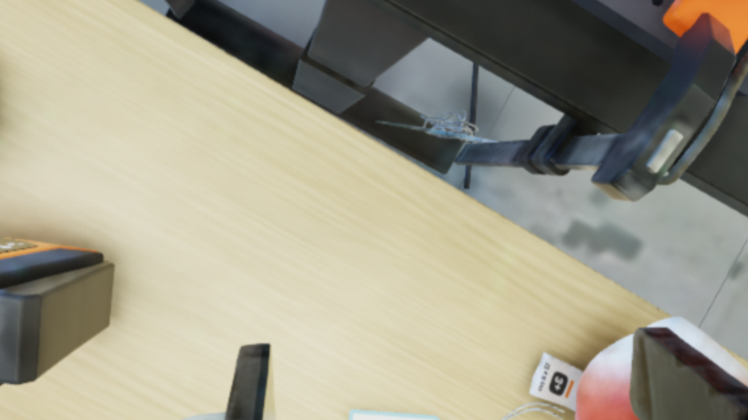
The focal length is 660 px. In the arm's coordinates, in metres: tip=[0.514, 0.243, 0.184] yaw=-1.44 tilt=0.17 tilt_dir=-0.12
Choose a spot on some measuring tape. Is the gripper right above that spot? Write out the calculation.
Measuring tape: at (29, 289)
Where the gripper would land: (368, 265)
Offset right in the image ≈ -0.123 m
Offset up in the image ≈ 0.010 m, ignoring height (the point only appears below the landing spot because of the viewpoint)
Image right, in the arm's axes = (cos(yaw), sin(yaw)) = (cos(-1.44), sin(-1.44)) = (0.130, -0.991)
Image up, in the arm's axes = (-sin(yaw), cos(yaw)) = (0.991, 0.130)
Move = offset right × image right + offset up × image up = -0.123 × (0.130, -0.991) + 0.010 × (0.991, 0.130) = (-0.006, 0.123) m
Target = tip + move = (0.514, 0.243) + (-0.006, 0.123) = (0.508, 0.366) m
Distance to move = √((-0.006)² + 0.123²) = 0.123 m
Lined up (within 0.02 m)? 0.123 ≥ 0.02, so no
